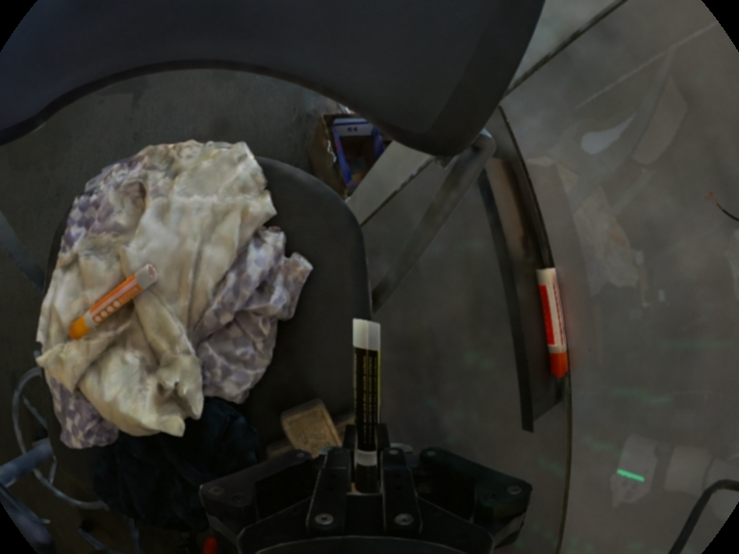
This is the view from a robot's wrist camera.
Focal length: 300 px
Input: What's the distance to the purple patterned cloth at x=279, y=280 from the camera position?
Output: Roughly 32.9 cm
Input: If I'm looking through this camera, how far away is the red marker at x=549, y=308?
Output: Roughly 28.9 cm
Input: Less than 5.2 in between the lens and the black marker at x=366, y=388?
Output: No
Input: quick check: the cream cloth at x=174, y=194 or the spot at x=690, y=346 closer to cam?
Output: The spot at x=690, y=346
